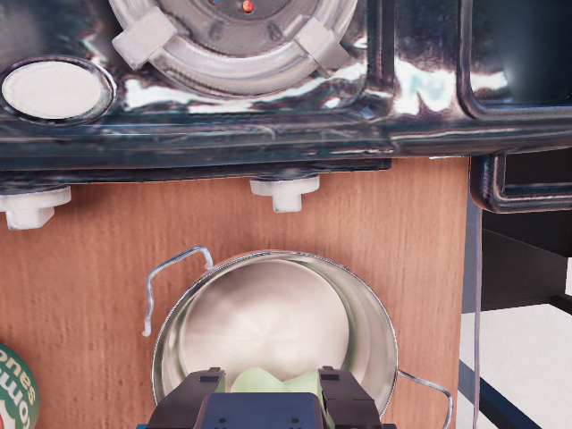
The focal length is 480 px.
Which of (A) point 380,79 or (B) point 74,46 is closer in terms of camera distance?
(B) point 74,46

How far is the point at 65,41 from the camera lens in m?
0.144

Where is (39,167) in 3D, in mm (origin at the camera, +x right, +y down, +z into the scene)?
(-76, -15, 149)

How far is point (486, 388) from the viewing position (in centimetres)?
61.0

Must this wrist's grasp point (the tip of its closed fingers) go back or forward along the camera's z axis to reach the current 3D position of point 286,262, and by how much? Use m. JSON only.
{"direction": "forward", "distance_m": 0.027}

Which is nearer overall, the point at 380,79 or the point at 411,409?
the point at 380,79

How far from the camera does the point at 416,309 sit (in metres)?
0.234

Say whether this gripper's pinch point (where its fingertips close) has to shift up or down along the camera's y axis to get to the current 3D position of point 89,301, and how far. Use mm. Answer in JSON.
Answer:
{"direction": "up", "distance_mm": 31}

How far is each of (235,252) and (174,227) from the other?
0.092 feet

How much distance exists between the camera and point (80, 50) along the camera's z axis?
14.5 centimetres

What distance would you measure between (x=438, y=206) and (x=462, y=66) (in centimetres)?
7.7

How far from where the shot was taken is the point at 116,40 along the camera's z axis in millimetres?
140

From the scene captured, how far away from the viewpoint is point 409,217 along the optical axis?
0.735 feet

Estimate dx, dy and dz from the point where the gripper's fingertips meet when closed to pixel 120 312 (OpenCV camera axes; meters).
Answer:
(-0.064, -0.026, 0.016)

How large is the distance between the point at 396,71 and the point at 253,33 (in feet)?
0.164

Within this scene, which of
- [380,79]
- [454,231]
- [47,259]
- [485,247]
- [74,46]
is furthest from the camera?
[485,247]

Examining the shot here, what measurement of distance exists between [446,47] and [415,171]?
0.218 feet

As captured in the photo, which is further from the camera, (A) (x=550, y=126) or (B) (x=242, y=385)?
(B) (x=242, y=385)

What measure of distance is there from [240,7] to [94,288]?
12.6 cm

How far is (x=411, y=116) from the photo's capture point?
0.167 m

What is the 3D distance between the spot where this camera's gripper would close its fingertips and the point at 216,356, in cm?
3.7

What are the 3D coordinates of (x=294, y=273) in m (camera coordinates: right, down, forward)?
(0.004, 0.026, 0.216)

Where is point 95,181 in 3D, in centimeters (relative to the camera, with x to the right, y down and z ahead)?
(-6.2, -1.1, 15.7)

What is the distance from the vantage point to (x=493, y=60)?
0.668ft

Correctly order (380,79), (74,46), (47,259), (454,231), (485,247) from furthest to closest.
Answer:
(485,247), (454,231), (47,259), (380,79), (74,46)

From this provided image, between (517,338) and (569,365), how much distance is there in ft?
0.584

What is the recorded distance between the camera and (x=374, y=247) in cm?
22.3
